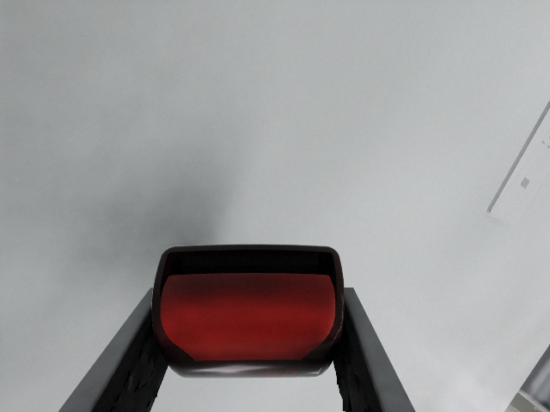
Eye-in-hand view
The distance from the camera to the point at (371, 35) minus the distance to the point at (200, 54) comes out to 36 millimetres.
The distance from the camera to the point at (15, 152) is 104 millimetres.
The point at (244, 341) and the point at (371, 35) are 147 millimetres apart.
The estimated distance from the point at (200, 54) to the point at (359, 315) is 104 millimetres.
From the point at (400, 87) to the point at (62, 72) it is 158 millimetres.
